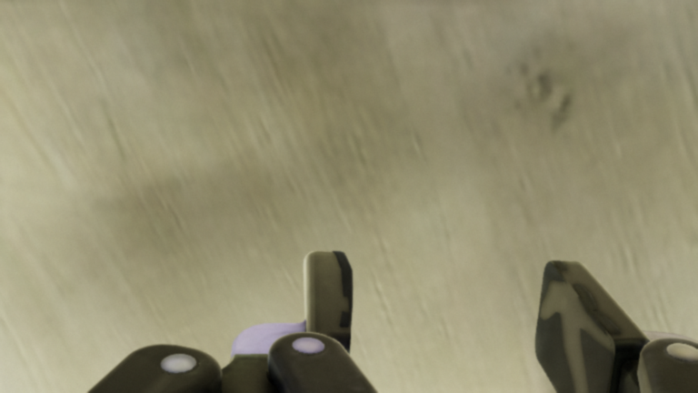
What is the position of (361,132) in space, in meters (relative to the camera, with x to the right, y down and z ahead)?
(0.004, -0.020, 0.264)

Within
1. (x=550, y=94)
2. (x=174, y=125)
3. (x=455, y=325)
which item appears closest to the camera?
(x=550, y=94)

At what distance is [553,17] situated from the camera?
0.240 metres

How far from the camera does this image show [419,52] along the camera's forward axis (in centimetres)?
25.0

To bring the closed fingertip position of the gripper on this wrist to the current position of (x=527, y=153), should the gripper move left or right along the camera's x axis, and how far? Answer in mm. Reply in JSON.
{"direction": "right", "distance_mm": 37}

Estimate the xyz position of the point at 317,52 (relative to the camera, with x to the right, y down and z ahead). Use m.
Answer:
(-0.010, -0.044, 0.254)

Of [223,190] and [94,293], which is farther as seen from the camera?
[94,293]

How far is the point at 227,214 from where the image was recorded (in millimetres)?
285

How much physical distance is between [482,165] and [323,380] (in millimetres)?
163

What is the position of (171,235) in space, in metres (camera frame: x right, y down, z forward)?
(-0.062, 0.013, 0.291)

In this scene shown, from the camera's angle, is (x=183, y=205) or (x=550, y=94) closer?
(x=550, y=94)

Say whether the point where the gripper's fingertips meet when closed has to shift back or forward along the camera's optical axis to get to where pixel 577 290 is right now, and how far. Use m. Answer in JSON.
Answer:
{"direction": "back", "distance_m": 0.019}

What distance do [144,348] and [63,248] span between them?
0.196 meters

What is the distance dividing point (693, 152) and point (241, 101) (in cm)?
14.0

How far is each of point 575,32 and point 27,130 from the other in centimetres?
17.9

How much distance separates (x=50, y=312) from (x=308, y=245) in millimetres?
106

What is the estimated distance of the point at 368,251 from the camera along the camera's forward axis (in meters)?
0.284

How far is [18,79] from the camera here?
271 mm

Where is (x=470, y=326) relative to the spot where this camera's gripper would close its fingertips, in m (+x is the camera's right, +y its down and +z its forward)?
(0.024, 0.024, 0.122)

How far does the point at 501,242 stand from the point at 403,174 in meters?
0.040

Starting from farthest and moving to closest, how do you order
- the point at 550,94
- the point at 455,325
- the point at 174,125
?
the point at 455,325, the point at 174,125, the point at 550,94

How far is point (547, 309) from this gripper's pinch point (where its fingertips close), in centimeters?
2.1

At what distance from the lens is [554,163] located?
261 mm

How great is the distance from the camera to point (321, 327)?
133 millimetres

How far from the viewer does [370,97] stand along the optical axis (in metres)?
0.259

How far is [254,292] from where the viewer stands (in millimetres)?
298

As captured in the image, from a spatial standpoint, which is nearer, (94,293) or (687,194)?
(687,194)
